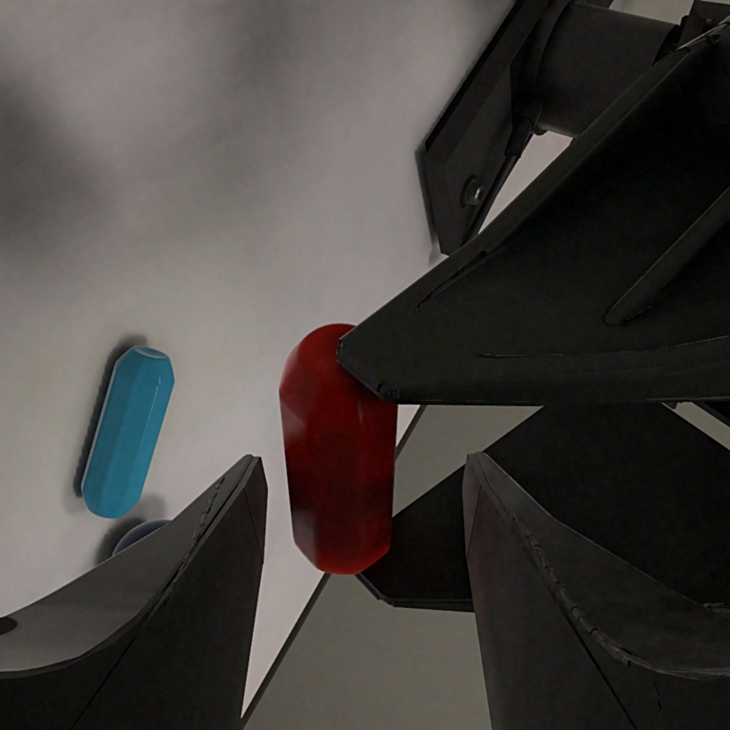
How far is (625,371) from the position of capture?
0.105 metres

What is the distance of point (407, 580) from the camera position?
15.0cm

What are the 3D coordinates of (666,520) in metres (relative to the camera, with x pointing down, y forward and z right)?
(0.030, 0.160, 0.058)

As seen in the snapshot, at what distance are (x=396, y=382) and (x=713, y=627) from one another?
0.048 metres

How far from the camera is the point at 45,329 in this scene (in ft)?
0.713

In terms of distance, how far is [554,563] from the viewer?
0.304 feet

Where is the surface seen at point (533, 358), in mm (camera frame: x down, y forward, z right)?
(-1, 107, 22)

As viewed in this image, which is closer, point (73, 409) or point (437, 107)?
point (73, 409)

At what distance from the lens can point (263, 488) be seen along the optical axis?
147mm

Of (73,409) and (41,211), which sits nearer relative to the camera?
(41,211)

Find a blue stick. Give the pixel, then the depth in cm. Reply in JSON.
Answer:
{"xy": [119, 467], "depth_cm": 24.5}

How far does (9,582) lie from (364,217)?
0.645 ft

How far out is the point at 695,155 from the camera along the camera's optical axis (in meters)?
0.138

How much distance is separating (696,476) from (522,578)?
8.5 centimetres

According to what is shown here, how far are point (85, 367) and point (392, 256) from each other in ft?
0.628

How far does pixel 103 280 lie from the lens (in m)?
0.229

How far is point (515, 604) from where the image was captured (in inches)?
4.10

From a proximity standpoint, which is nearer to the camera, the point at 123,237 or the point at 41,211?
the point at 41,211
